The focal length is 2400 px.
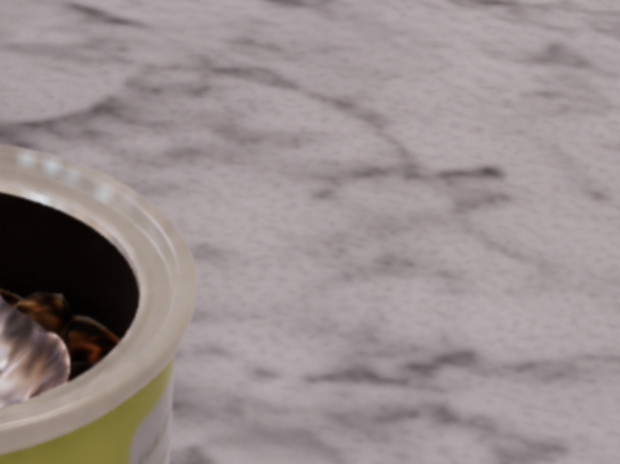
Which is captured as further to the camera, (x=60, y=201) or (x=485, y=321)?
(x=485, y=321)

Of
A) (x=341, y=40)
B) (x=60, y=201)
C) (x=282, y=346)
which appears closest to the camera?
(x=60, y=201)

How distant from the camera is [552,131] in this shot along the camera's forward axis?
0.556 m

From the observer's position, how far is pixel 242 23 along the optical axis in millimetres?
597

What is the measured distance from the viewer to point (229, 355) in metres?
0.458

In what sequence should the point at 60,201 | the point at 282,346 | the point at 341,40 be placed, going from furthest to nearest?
the point at 341,40, the point at 282,346, the point at 60,201

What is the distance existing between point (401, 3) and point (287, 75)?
5.6 centimetres

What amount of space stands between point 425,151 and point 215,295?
0.084 metres

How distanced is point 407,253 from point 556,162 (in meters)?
0.059

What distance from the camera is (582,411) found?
0.450 metres

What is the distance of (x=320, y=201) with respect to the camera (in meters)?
0.517

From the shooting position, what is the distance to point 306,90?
56.6 centimetres

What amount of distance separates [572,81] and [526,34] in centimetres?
2.8

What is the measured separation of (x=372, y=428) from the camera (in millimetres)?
440

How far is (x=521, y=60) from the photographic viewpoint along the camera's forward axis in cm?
59.0

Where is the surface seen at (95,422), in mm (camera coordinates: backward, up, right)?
(-331, -26, -30)

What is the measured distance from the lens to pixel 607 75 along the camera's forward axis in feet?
1.922

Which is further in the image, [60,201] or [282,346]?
[282,346]

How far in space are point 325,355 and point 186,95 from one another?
11.7cm

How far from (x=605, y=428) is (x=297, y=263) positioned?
0.261ft

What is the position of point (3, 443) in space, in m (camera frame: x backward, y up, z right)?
(-0.319, -0.028, -0.041)

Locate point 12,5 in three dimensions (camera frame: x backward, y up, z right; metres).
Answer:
(-0.597, 0.056, -0.074)
